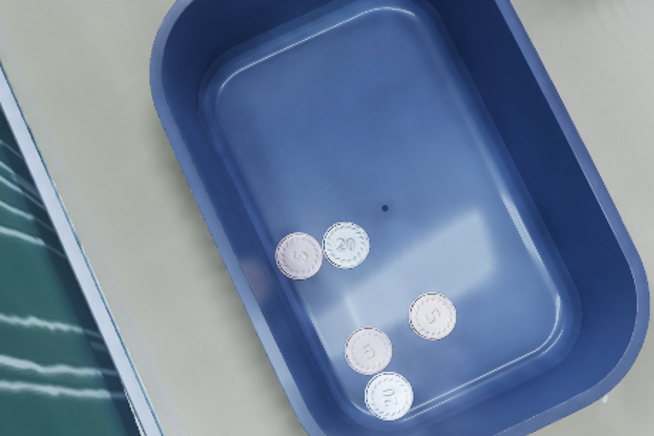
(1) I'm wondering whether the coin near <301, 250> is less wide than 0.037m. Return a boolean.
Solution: True
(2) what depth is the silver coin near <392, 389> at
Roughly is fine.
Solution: Along the camera's viewing axis, the silver coin near <392, 389> is 0.45m out.
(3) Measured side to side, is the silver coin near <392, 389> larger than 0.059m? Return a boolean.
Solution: False
